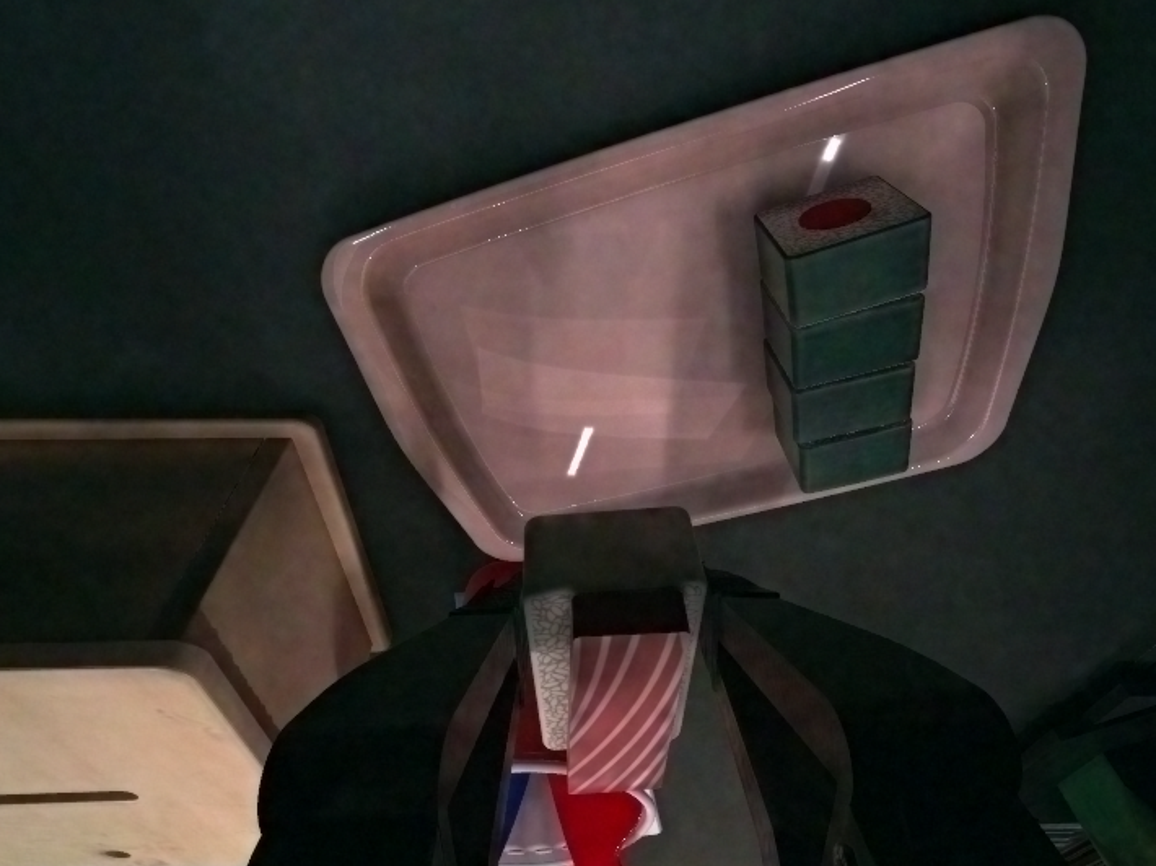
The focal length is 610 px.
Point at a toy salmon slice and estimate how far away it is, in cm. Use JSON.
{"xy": [621, 645], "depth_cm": 12.2}
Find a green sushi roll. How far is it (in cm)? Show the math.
Location: (837, 267)
Edges: (760, 274), (931, 223)
Span in pixels = √((931 − 760)² + (274 − 223)²) = 178 px
True span ≈ 4.8 cm
Distance from the camera = focal length × true span / span in pixels = 610 × 4.8 / 178 = 16.4 cm
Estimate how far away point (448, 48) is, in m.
0.16
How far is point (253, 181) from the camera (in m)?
0.18
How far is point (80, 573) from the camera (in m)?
0.18
